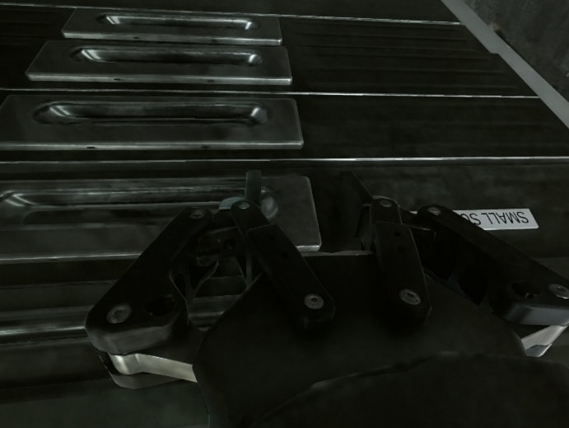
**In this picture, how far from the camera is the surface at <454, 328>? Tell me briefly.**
Looks like 7.4 cm.

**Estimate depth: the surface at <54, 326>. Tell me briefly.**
About 11.3 cm from the camera.

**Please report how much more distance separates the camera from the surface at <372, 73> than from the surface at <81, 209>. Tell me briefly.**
By about 9.2 cm.

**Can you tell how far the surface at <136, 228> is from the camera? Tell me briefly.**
Estimated at 14.6 cm.

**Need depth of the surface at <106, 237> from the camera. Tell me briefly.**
The surface at <106, 237> sits about 14.2 cm away.

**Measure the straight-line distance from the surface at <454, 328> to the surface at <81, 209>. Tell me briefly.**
About 18.9 cm, straight-line.

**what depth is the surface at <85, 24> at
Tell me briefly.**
Around 25.9 cm.

